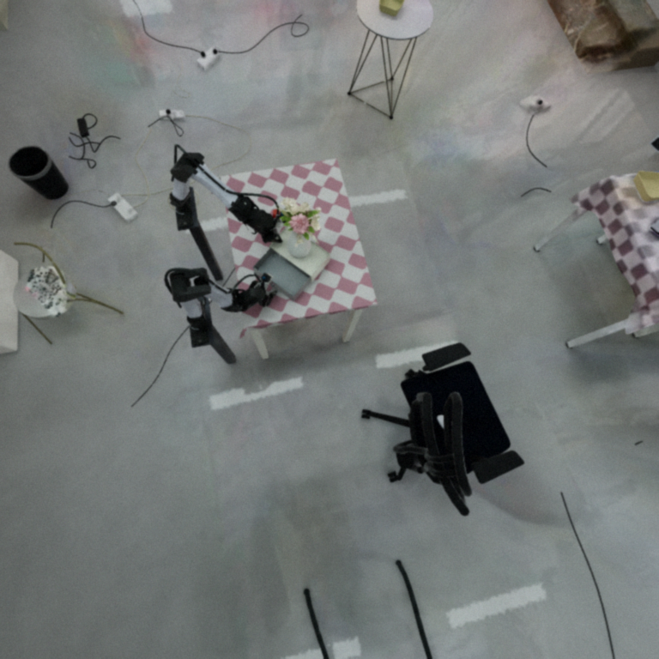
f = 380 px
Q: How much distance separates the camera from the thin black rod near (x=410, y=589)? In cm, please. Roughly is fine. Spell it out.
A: Two hundred seven centimetres
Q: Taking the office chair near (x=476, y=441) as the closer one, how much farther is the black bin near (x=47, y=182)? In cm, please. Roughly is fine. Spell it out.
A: Sixty-two centimetres
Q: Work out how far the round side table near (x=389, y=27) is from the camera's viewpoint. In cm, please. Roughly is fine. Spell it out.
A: Two hundred forty-five centimetres
